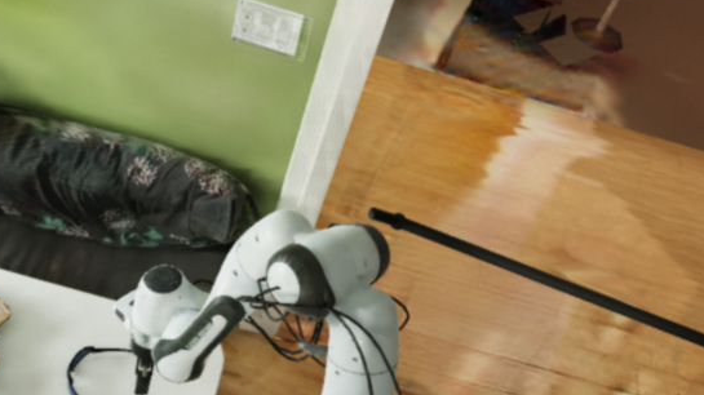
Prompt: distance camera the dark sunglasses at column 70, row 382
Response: The dark sunglasses at column 70, row 382 sits about 1.74 metres away.

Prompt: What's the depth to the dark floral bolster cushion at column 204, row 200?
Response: It's roughly 2.23 metres from the lens.

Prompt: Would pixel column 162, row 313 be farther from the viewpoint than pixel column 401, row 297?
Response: no

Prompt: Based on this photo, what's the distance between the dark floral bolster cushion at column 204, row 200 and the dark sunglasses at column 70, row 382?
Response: Around 0.65 metres.

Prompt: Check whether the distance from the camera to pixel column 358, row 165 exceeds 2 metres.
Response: yes

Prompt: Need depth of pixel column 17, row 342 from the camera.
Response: 1.81 metres.

